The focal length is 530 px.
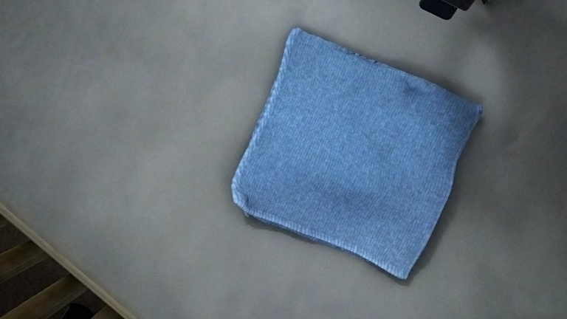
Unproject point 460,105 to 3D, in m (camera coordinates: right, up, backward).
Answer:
(0.128, 0.039, -0.382)

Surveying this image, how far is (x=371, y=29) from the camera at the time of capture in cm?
40.9

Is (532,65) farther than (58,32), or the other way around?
(58,32)

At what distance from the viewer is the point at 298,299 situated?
0.41 meters

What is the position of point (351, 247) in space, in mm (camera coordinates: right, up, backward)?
(52, -67, -403)

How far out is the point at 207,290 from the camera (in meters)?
0.42

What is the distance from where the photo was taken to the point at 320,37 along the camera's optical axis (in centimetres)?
41.4

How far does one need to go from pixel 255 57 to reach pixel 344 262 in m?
0.17

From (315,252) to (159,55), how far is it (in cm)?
20.2

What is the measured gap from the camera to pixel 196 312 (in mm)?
421

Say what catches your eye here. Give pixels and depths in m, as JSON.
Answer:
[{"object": "blue towel", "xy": [334, 119], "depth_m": 0.404}]

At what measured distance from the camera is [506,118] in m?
0.40

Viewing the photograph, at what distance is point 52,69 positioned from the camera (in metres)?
0.44

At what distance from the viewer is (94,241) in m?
0.43

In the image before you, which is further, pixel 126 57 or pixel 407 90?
pixel 126 57

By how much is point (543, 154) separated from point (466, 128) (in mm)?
66

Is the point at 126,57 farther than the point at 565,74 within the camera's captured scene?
Yes

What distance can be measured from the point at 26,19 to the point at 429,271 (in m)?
0.39
